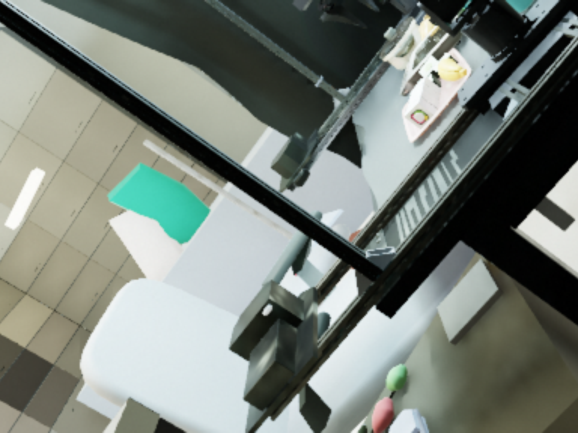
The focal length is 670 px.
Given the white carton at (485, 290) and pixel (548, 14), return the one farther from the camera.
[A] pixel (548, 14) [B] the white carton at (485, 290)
[B]
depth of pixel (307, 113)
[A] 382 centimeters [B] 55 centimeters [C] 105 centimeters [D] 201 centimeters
[D]
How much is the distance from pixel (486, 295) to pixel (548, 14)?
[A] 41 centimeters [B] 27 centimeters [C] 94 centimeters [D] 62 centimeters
[A]
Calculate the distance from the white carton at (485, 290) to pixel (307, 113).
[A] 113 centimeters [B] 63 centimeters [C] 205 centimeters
[A]
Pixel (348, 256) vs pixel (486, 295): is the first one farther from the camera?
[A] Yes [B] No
[B]
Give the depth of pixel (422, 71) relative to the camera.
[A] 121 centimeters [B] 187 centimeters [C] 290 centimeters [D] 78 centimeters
[A]
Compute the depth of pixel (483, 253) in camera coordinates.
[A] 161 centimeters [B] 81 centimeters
[B]
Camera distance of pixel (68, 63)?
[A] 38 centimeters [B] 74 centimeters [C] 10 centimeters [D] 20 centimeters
[B]
